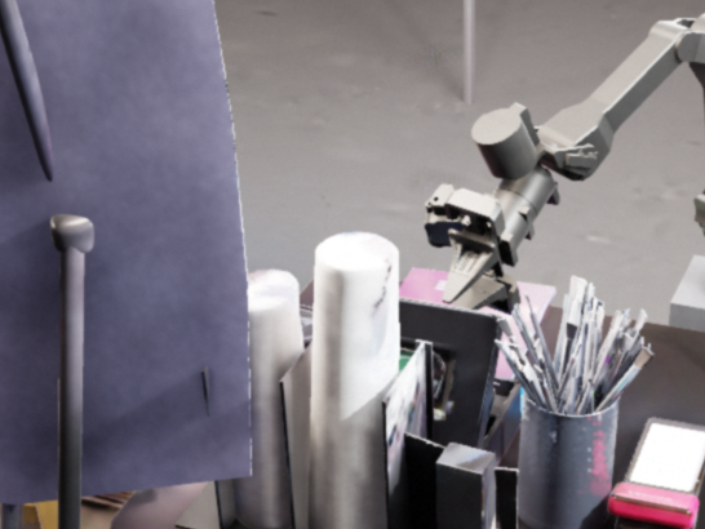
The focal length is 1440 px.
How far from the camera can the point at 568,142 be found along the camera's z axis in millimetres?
1626

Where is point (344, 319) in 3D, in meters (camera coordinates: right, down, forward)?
(-0.008, 0.053, 1.377)

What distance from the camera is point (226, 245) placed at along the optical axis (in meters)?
1.388

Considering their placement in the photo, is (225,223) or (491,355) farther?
(491,355)

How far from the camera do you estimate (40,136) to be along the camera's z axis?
4.645 ft

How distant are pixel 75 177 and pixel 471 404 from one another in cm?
47.5

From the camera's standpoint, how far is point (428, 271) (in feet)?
6.614

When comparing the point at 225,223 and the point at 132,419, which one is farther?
the point at 132,419

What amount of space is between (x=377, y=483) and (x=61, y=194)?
1.420 feet

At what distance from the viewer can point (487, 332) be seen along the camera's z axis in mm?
1526

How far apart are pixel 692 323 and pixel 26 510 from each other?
3.983ft

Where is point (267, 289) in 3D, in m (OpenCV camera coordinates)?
(-0.084, 0.025, 1.435)

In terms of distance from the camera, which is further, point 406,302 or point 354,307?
point 406,302

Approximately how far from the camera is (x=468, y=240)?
156.0 cm

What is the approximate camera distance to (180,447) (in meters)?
1.494

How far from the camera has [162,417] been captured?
1489mm

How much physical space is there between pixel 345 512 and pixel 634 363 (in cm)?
33.3
